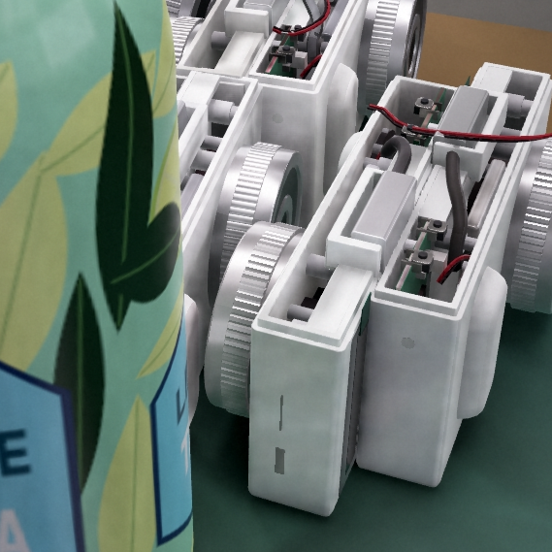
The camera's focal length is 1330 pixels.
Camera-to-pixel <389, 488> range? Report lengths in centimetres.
33.9 cm
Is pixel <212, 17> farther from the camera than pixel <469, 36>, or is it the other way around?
Pixel <469, 36>
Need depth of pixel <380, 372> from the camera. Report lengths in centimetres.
32.0 cm
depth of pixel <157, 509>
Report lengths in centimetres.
24.3 cm
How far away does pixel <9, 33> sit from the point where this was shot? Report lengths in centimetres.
17.3 cm
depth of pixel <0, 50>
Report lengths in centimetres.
17.3 cm
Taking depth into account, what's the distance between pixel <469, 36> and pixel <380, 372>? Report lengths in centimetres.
122.8 cm
